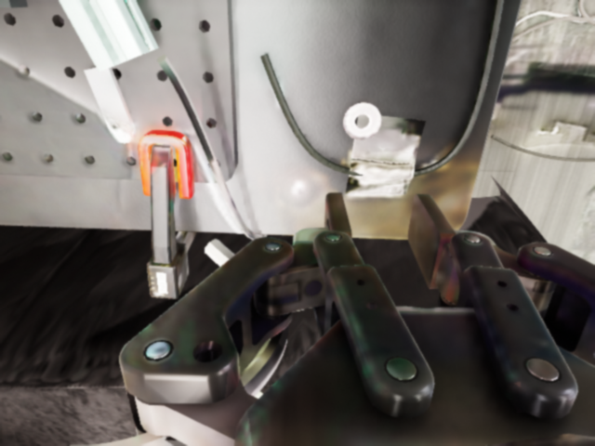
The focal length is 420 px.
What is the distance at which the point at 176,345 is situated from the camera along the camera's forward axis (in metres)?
0.09

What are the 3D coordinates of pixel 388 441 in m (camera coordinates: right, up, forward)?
(0.015, -0.036, 0.069)

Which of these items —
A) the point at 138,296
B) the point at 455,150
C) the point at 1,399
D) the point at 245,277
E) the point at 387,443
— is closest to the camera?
the point at 387,443

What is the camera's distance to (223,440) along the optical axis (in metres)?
0.08

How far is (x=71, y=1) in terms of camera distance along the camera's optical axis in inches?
7.42

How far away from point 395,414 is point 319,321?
0.06m

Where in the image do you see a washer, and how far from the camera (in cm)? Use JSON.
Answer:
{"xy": [350, 127], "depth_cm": 24.9}

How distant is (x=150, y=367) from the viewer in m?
0.08

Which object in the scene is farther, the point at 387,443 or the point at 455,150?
the point at 455,150

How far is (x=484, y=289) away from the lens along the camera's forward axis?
0.10 meters

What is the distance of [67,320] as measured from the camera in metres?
0.39

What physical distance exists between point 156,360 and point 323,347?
0.112 ft

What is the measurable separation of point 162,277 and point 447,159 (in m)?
0.19

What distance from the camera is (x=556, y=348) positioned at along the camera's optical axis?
8.0 cm

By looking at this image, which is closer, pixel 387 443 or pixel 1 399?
pixel 387 443

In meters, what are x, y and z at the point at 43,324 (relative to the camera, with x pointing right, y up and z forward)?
(-0.234, -0.094, 0.383)

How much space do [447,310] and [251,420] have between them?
0.179 ft

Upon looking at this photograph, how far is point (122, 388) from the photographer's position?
318mm
